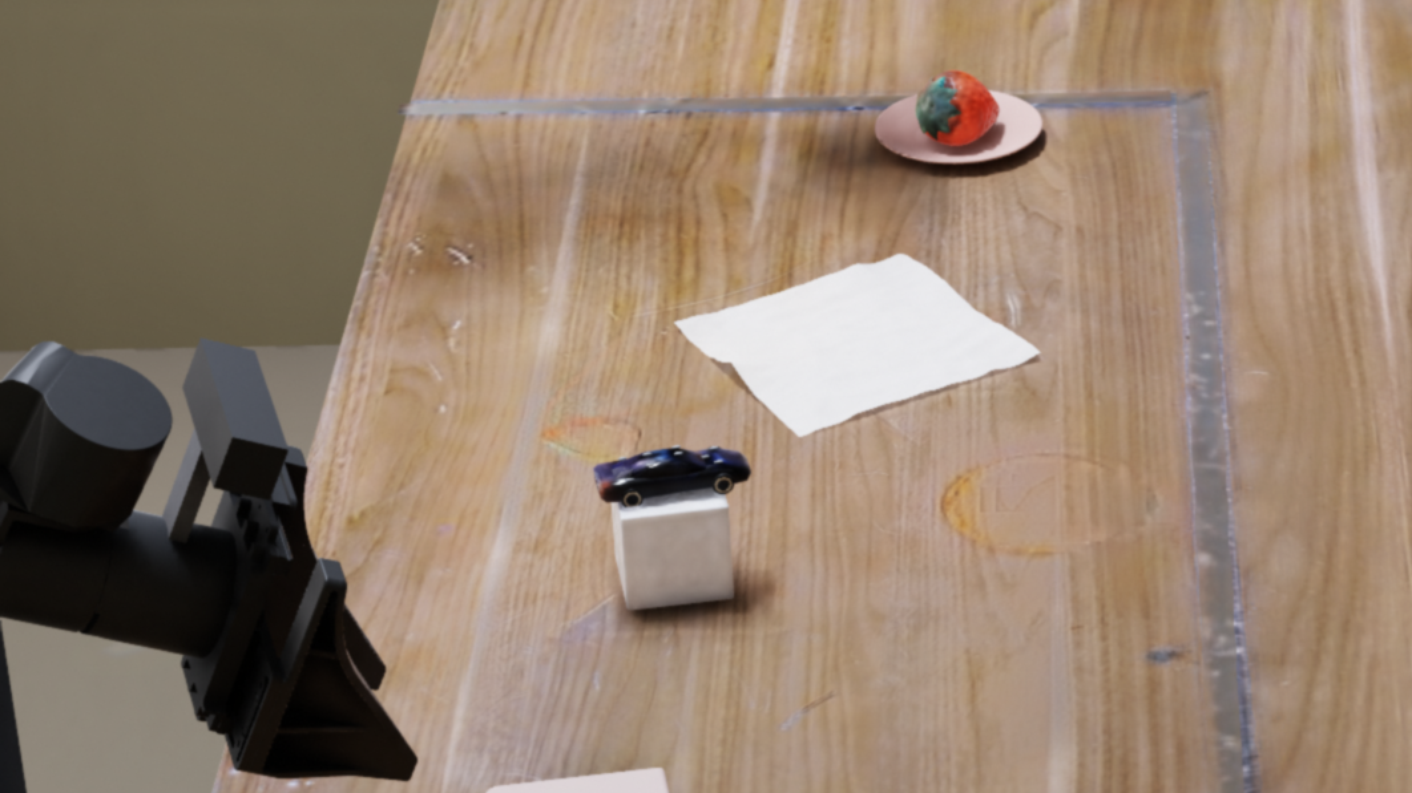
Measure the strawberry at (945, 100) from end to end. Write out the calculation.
Actual span ~ 4.4 cm
Edges: (926, 82), (981, 136)
Span in the image = sqrt((981 - 926)**2 + (136 - 82)**2) = 77 px
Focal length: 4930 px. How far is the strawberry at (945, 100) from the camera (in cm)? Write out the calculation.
Depth = focal length * actual span / span in the image = 4930 * 4.4 / 77 = 281.7 cm
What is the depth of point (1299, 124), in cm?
285.6
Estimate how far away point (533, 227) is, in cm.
278.2
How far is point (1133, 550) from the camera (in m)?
2.45
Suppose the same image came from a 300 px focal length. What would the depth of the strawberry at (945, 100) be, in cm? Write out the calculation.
Depth = focal length * actual span / span in the image = 300 * 4.4 / 77 = 17.1 cm
